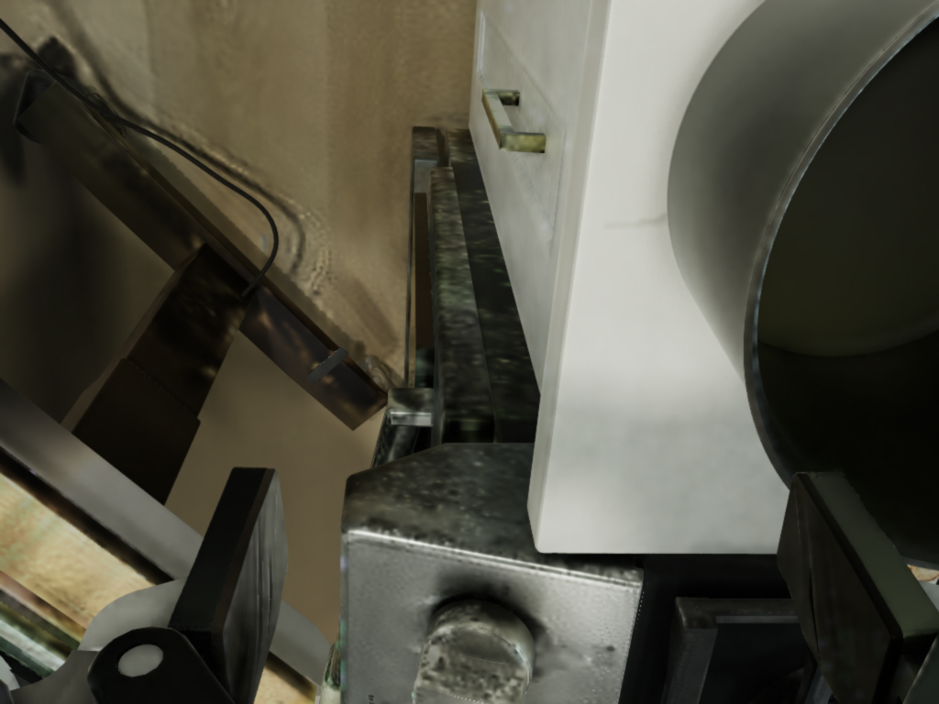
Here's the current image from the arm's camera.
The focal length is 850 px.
How far ahead of the fingertips, along the approach axis, is pixel (587, 379)? I need it in cm.
Roughly 16 cm ahead of the tips.

Relative to the gripper, how far over to the left or right is pixel (925, 379)? I need it in cm.
It's 15 cm to the right.

Please say distance from gripper finger tip until pixel (668, 464). I need it in cm.
20 cm from the fingertips.

How far forward, along the gripper's axis, is pixel (925, 379) from the tips of the jaws? I need it in cm.
Pixel (925, 379): 13 cm.

Identify whether pixel (587, 379) is left or right of the gripper in the image.
Right!

